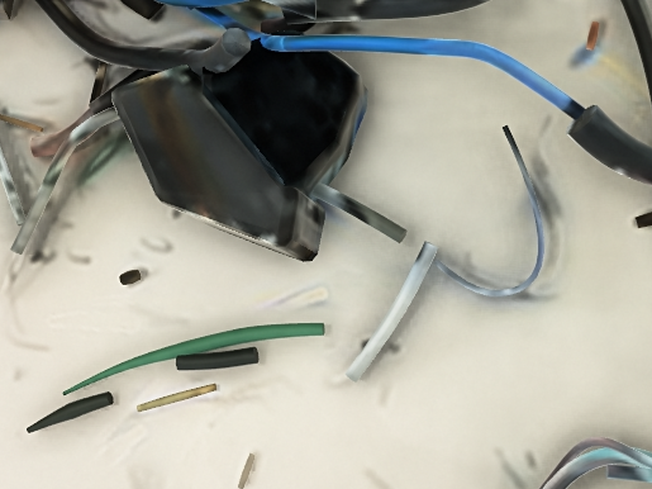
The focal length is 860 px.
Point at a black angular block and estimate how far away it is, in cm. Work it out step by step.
Position in the image: (242, 164)
Opposite edges: (116, 88), (342, 165)
Apparent span = √((342 - 116)² + (165 - 88)²) = 239 px
Physical span ≈ 5.7 cm
Distance = focal length · physical span / apparent span = 860 · 5.7 / 239 = 20.5 cm
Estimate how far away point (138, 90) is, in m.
0.201
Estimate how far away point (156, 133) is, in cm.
20.2
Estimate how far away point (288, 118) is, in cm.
20.0
